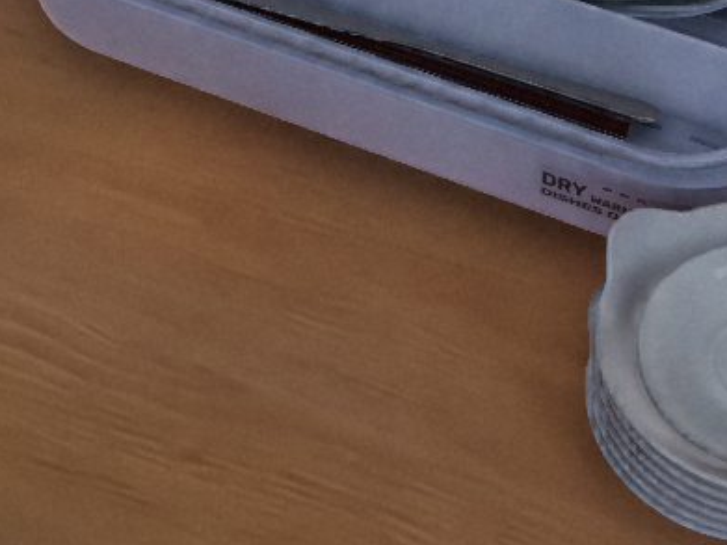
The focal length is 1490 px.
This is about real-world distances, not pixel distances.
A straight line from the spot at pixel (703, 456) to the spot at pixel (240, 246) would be 23 cm long.
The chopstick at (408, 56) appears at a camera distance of 63 cm.
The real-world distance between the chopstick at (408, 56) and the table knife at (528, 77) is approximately 5 cm.
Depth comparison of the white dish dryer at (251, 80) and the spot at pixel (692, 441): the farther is the white dish dryer at (251, 80).
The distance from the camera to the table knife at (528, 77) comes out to 62 cm.
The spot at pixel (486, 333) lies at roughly 61 cm from the camera.
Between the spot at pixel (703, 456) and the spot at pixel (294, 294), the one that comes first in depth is the spot at pixel (703, 456).
